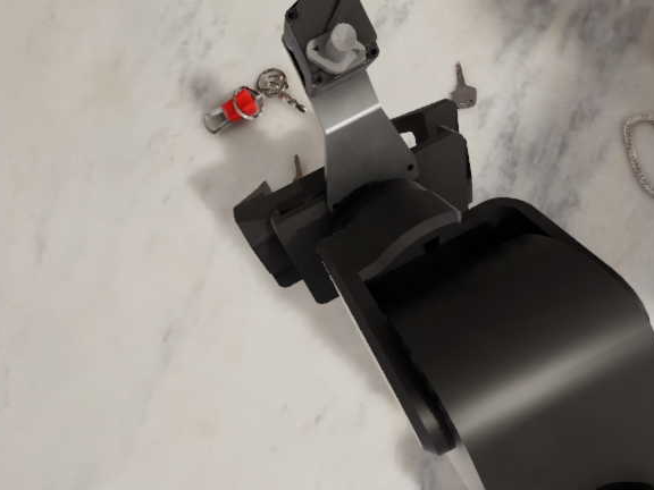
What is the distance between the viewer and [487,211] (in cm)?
12.2

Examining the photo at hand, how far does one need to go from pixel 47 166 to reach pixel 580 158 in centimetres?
50.2

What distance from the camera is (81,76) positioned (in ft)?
1.011

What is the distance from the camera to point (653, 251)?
0.310 m

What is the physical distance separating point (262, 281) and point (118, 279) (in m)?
0.134

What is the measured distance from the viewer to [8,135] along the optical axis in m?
0.303

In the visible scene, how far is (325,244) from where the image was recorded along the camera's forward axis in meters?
0.138

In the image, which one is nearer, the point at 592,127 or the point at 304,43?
the point at 304,43

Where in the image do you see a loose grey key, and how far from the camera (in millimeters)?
[461, 89], 313 millimeters

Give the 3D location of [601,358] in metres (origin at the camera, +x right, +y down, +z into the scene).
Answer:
(0.070, 0.029, 0.087)

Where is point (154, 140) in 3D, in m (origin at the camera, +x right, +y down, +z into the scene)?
(-0.165, -0.100, 0.306)

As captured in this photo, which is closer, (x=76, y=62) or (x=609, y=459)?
(x=609, y=459)

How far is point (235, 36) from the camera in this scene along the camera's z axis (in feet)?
1.031

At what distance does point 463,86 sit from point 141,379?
402 millimetres

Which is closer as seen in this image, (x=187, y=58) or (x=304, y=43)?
(x=304, y=43)

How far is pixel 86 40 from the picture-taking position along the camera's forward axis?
12.23 inches

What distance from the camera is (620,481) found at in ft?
0.324

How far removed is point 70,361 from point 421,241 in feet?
1.106
